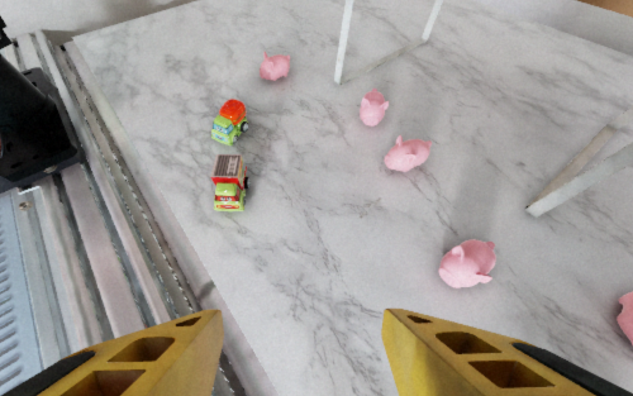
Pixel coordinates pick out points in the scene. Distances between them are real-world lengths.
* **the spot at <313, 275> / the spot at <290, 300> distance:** 2.9 cm
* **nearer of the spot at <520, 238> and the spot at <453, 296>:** The spot at <453, 296>
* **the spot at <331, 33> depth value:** 44.3 cm
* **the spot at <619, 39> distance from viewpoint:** 43.5 cm
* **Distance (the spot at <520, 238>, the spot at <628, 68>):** 40.7 cm
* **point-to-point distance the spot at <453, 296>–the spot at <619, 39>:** 55.2 cm
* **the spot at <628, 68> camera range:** 41.5 cm
